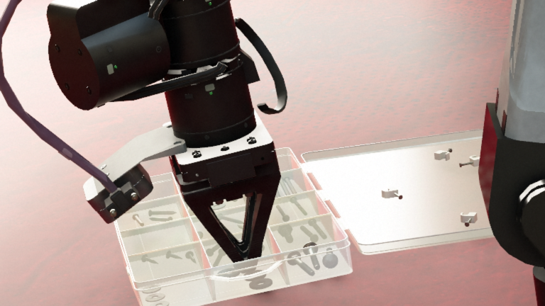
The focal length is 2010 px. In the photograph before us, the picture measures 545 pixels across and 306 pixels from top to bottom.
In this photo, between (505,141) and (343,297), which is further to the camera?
(343,297)

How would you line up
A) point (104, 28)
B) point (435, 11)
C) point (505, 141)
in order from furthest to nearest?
point (435, 11)
point (104, 28)
point (505, 141)

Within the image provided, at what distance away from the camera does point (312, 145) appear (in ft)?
5.580

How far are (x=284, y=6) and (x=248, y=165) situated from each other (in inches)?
34.93

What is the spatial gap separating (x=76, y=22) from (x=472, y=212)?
0.337 metres

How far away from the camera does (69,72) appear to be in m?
1.310

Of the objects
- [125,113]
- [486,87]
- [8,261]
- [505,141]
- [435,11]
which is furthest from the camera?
[435,11]

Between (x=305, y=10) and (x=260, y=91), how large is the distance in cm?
29.8

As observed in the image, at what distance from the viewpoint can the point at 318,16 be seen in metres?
2.137

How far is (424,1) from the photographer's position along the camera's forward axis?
2124 mm

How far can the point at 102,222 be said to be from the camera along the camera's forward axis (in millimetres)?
1598

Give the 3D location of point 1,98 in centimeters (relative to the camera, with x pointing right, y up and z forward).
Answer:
(-27.3, 5.5, 203.0)

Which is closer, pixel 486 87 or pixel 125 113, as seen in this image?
pixel 486 87

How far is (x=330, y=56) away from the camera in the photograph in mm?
1972

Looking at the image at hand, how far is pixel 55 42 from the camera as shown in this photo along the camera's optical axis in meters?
1.309

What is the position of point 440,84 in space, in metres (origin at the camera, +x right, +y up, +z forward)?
(0.151, 0.062, 1.812)

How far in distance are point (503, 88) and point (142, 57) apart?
33.8 cm

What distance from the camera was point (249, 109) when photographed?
1368 mm

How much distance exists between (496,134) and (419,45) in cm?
94.3

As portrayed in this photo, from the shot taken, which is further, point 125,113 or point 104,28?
point 125,113

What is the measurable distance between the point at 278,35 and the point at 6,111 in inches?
11.88

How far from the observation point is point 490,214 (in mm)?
1022

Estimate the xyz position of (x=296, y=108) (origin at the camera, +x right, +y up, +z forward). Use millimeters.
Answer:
(22, 41, 1818)
